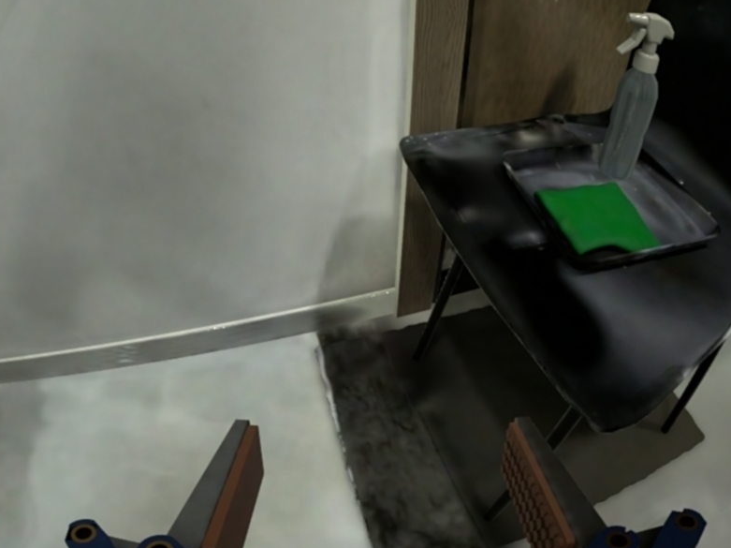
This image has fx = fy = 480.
Query: What's the left-right separation from the fingertips to the green cloth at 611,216? Measure in centimetres.
Result: Right: 25.3 centimetres.
Query: What's the left-right separation from the fingertips to point 616,407? Measure in centimetres.
Result: Right: 18.6 centimetres.
Query: What's the left-right separation from the fingertips to point 564,334? Measure in centimetres.
Result: Right: 16.1 centimetres.
Query: What's the left-right separation from the fingertips to point 575,396? Measure in centimetres.
Result: Right: 15.6 centimetres.
Query: Where is the green cloth vertically relative to where my hand is pointing, in the wrist camera image? Measure in centimetres.
Result: Up: 1.9 centimetres.
Query: Tell me the distance between the camera and the green cloth. Measure in centimetres.
Result: 46.3 centimetres.
Query: how far do I still have to push forward to be even with point 564,334
Measure in centimetres.
Result: 21.5 centimetres.
